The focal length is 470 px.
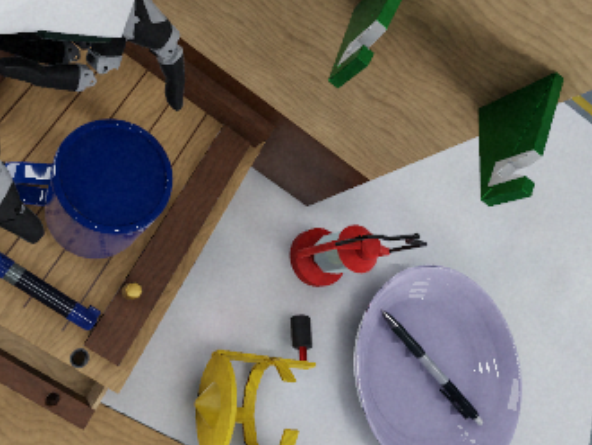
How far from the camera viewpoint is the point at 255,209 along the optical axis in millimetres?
449

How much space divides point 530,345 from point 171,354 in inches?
16.47

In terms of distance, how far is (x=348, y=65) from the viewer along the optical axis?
195mm

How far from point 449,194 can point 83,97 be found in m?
0.421

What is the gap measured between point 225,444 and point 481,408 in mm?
307

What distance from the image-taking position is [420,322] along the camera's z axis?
1.693 ft

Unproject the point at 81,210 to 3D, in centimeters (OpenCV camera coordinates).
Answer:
(-11.4, -0.6, 22.9)

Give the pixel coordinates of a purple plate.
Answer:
(454, 309)

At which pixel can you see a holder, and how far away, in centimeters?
(217, 374), 35.8 centimeters

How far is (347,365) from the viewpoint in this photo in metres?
0.468

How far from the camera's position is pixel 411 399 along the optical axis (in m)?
0.492

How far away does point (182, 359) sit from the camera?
388mm

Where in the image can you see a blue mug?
[94, 180]

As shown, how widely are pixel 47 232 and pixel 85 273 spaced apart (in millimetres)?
39

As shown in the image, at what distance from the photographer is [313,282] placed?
451 mm

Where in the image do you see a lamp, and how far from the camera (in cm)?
(322, 253), 43.0 cm

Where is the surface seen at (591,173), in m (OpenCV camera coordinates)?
(0.389, -0.071, 0.719)

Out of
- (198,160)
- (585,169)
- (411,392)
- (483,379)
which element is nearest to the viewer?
(198,160)

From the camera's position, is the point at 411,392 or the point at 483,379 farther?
the point at 483,379

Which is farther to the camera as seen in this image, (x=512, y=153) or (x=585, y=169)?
(x=585, y=169)

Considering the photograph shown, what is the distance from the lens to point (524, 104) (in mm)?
256
